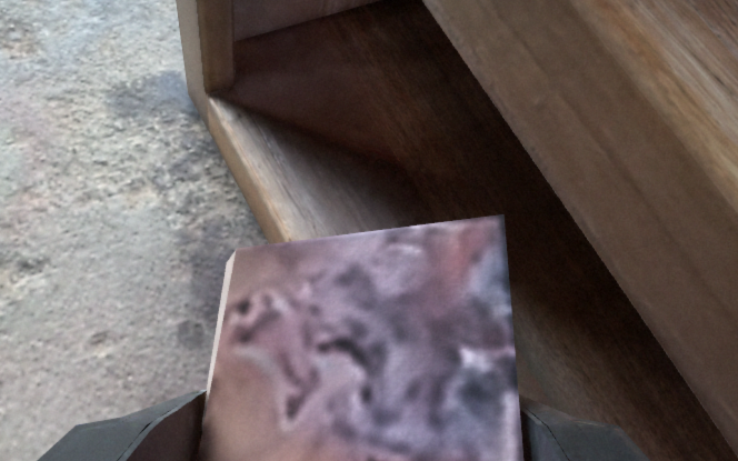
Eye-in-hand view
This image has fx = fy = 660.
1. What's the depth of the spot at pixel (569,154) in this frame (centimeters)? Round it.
20 cm.
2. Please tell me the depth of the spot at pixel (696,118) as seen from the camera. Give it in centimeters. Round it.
16 cm.
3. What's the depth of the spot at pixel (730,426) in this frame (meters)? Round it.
0.18 m.
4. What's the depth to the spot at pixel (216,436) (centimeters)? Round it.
13 cm.
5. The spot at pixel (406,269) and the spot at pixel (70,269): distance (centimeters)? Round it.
54 cm.
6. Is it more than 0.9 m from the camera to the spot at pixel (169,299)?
No.
